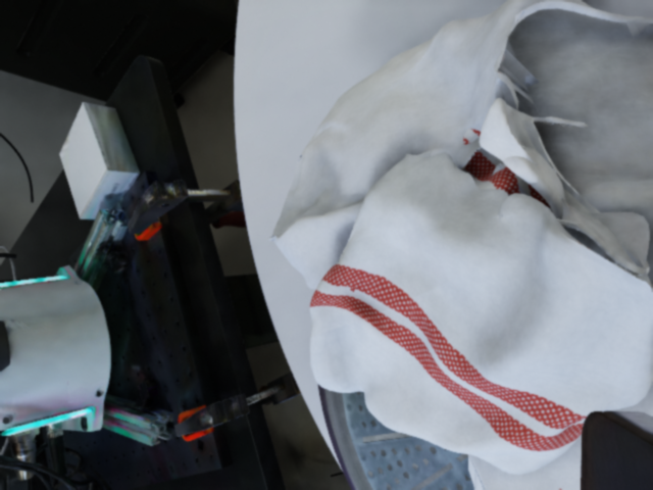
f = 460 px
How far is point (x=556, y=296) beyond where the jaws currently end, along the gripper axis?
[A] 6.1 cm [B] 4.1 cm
A
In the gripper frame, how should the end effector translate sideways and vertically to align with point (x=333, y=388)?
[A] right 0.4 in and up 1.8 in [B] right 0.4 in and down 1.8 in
B
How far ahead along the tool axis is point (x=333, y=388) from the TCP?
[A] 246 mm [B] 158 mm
B
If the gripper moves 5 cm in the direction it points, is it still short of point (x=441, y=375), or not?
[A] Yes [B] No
A
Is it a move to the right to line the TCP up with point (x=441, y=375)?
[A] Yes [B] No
A
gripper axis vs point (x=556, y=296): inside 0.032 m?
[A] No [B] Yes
A
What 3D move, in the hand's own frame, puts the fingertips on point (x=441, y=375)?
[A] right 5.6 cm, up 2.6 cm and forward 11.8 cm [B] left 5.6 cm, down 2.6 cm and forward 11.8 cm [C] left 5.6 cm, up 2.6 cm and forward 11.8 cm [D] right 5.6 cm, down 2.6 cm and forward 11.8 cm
D
